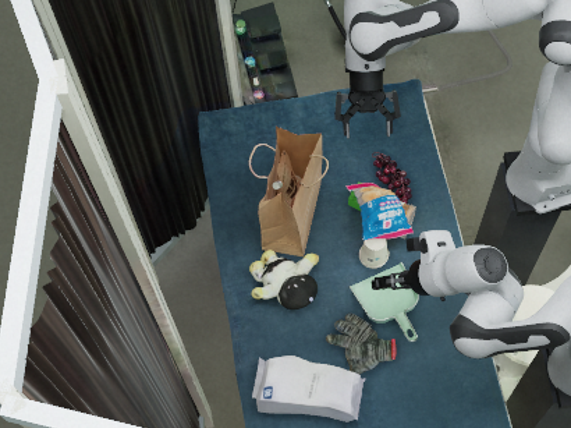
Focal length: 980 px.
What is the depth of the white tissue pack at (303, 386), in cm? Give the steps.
Physical size ≈ 24.0 cm
Edge pixels: (254, 381), (361, 393)
Apparent size = √((361 - 254)² + (393 - 381)²) = 108 px
Depth = focal length · physical size / apparent size = 980 · 24.0 / 108 = 217.8 cm
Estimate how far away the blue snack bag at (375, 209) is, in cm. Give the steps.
Physical size ≈ 9.7 cm
Edge pixels: (360, 215), (399, 202)
Apparent size = √((399 - 360)² + (215 - 202)²) = 41 px
Depth = focal length · physical size / apparent size = 980 · 9.7 / 41 = 231.9 cm
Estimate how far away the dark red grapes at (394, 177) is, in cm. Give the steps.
Physical size ≈ 12.7 cm
Edge pixels: (376, 160), (412, 194)
Apparent size = √((412 - 376)² + (194 - 160)²) = 50 px
Depth = focal length · physical size / apparent size = 980 · 12.7 / 50 = 248.9 cm
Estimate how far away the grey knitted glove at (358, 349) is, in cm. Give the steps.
Physical size ≈ 10.3 cm
Edge pixels: (349, 365), (372, 329)
Apparent size = √((372 - 349)² + (365 - 329)²) = 43 px
Depth = focal length · physical size / apparent size = 980 · 10.3 / 43 = 234.7 cm
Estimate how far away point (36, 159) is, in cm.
124.9
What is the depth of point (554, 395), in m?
2.294
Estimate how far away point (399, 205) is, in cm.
231.0
